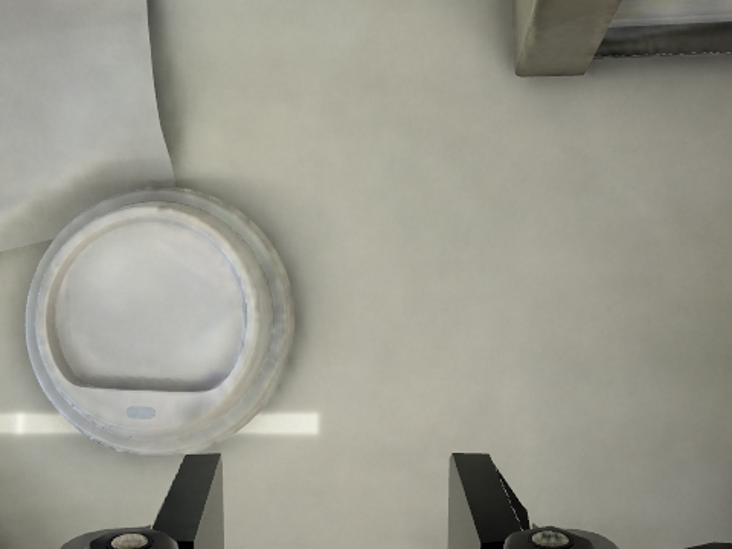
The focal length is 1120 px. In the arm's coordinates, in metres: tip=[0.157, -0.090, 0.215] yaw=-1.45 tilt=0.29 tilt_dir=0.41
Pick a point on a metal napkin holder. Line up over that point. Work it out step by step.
Metal napkin holder: pixel (552, 35)
Spot straight below the gripper: (389, 457)
Offset right in the picture ≈ 0.052 m
Offset up in the picture ≈ 0.129 m
Picture right, in the arm's axes = (cos(yaw), sin(yaw)) = (cos(-1.45), sin(-1.45)) = (0.121, -0.993)
Picture up, in the arm's axes = (-sin(yaw), cos(yaw)) = (0.993, 0.121)
Move = offset right × picture right + offset up × picture up = 0.052 × (0.121, -0.993) + 0.129 × (0.993, 0.121) = (0.134, -0.036) m
Target = tip + move = (0.157, -0.090) + (0.134, -0.036) = (0.291, -0.126) m
Distance to move = √(0.134² + (-0.036)²) = 0.139 m
Lined up to begin with (within 0.02 m)? 0.139 ≥ 0.02, so no
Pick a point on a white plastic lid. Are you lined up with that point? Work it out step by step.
White plastic lid: pixel (107, 317)
Spot straight below the gripper: (389, 457)
Offset right in the picture ≈ -0.091 m
Offset up in the picture ≈ 0.045 m
Picture right, in the arm's axes = (cos(yaw), sin(yaw)) = (cos(-1.45), sin(-1.45)) = (0.121, -0.993)
Picture up, in the arm's axes = (-sin(yaw), cos(yaw)) = (0.993, 0.121)
Move = offset right × picture right + offset up × picture up = -0.091 × (0.121, -0.993) + 0.045 × (0.993, 0.121) = (0.034, 0.096) m
Target = tip + move = (0.157, -0.090) + (0.034, 0.096) = (0.191, 0.006) m
Distance to move = √(0.034² + 0.096²) = 0.102 m
Lined up (within 0.02 m)? 0.102 ≥ 0.02, so no
